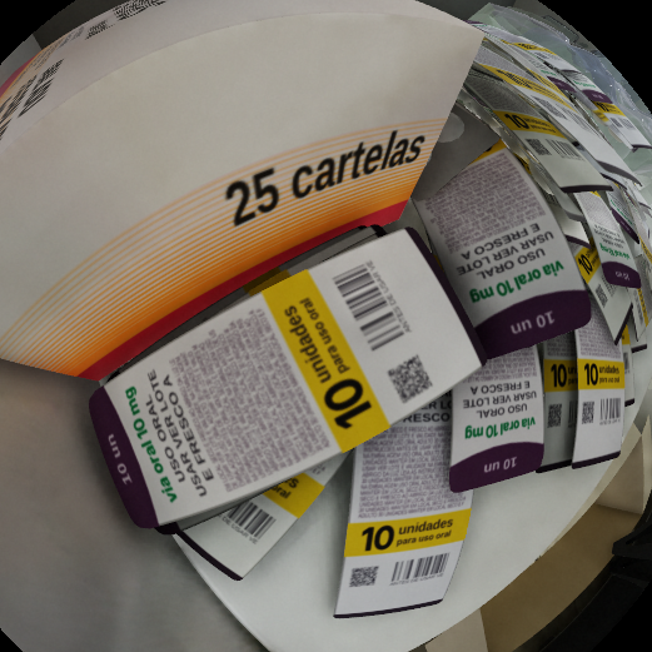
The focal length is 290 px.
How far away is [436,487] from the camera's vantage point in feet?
0.23

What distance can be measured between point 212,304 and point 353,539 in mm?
80

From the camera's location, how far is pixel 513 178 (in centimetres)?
6.9

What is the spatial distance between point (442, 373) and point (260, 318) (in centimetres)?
4.4

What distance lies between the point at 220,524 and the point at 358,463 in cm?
4.4

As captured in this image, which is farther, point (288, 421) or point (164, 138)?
point (288, 421)

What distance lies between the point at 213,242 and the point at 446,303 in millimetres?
57

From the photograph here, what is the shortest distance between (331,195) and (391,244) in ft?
0.06

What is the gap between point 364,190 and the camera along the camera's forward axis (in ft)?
0.24

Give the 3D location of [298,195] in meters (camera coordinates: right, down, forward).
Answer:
(-0.006, -0.029, 0.060)

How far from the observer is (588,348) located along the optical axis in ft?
0.27

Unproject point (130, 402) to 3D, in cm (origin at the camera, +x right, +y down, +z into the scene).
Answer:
(-4.9, 1.9, 5.9)

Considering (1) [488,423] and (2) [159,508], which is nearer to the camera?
(2) [159,508]

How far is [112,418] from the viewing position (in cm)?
5.8

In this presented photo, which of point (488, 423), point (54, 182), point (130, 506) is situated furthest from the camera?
point (488, 423)

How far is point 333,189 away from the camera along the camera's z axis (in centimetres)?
6.5

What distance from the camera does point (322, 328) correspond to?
6.4cm

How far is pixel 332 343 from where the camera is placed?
6.3cm

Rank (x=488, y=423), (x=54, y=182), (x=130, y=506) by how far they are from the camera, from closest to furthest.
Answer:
1. (x=54, y=182)
2. (x=130, y=506)
3. (x=488, y=423)

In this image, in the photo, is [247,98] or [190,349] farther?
[190,349]

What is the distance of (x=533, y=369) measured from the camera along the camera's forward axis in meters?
0.08

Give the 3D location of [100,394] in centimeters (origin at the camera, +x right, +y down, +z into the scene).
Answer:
(-6.2, 1.8, 6.0)
